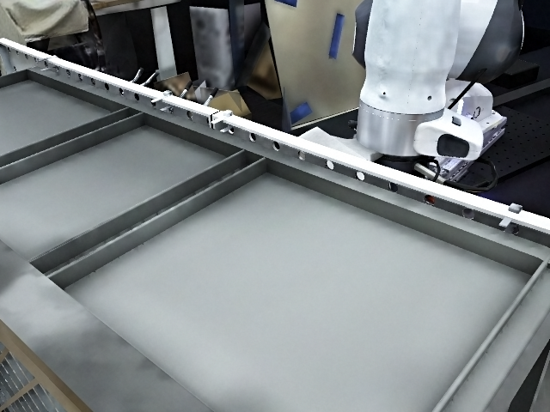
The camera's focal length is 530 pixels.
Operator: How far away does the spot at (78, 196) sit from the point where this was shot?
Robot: 37.4 centimeters
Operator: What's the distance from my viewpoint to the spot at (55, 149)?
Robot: 41.8 centimeters
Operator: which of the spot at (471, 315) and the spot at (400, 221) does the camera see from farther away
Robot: the spot at (400, 221)
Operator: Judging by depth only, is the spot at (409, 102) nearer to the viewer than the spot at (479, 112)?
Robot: yes
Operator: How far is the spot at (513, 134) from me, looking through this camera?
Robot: 117.6 centimeters
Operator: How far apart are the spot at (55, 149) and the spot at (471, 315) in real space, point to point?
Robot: 32.6 centimeters
